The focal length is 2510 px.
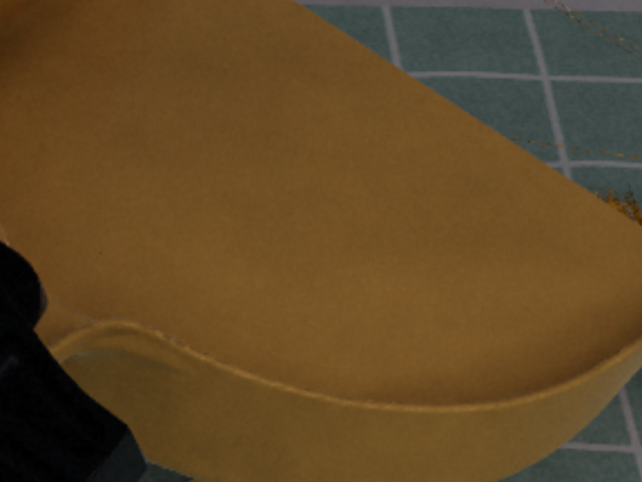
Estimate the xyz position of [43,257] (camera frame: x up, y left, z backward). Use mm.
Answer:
(-4, 63, -572)

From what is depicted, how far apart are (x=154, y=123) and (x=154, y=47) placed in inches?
1.07

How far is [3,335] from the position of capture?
38.2 centimetres

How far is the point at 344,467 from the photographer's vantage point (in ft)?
1.73

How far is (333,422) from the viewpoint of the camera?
0.51 metres

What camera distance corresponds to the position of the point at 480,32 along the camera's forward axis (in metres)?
0.83

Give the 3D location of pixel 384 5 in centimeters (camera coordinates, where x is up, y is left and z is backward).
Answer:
(7.7, -2.1, -83.3)

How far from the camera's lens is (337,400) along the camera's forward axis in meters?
0.51

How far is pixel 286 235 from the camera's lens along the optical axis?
592 mm

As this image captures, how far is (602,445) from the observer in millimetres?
701

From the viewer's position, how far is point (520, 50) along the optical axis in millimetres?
823

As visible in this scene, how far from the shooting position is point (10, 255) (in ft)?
1.35

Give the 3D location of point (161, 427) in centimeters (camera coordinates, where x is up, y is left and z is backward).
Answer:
(-3.9, 3.3, -52.4)
